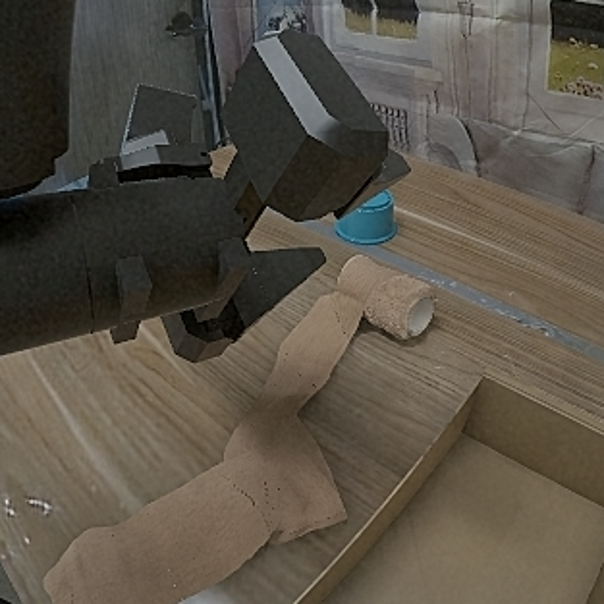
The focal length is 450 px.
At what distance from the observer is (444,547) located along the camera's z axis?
0.24 metres

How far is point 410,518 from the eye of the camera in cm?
26.2

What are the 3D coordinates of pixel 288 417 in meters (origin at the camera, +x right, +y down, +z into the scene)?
(-0.011, 0.087, 0.331)

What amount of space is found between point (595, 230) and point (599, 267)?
0.302ft

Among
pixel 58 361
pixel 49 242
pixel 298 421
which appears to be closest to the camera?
pixel 49 242

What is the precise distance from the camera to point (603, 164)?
0.48m

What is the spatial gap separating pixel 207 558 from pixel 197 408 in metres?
0.12

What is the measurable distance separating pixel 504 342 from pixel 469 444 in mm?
118

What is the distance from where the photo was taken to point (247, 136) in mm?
144

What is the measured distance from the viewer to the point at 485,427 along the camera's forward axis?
28.7 cm

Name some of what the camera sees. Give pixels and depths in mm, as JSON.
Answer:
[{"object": "tan bandage wrap", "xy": [134, 577], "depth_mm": 235}]

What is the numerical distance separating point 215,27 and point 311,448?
0.86 metres

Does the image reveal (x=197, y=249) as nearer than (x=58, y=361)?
Yes

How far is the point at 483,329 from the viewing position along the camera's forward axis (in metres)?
0.39

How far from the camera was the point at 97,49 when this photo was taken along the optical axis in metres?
1.44

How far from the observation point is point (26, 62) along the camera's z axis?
9.6cm

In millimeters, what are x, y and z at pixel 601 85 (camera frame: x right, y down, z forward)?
(364, -260, 414)

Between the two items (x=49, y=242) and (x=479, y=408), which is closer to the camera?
(x=49, y=242)
